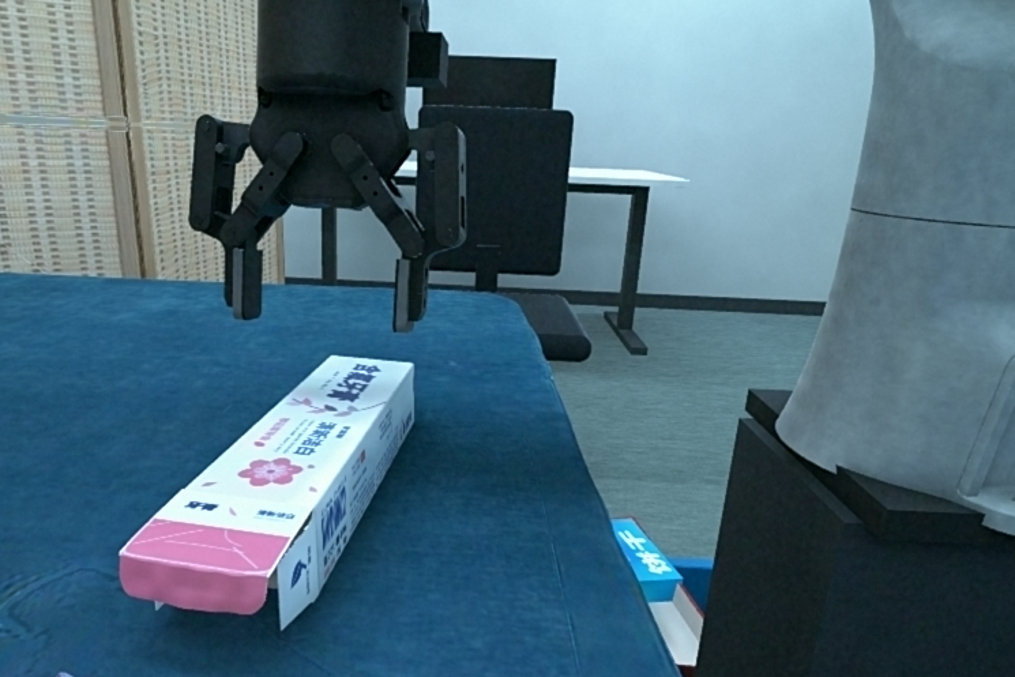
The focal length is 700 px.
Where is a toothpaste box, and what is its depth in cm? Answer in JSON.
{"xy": [260, 540], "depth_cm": 25.2}
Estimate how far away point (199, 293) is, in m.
0.79
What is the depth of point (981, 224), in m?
0.35
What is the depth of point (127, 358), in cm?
56.3
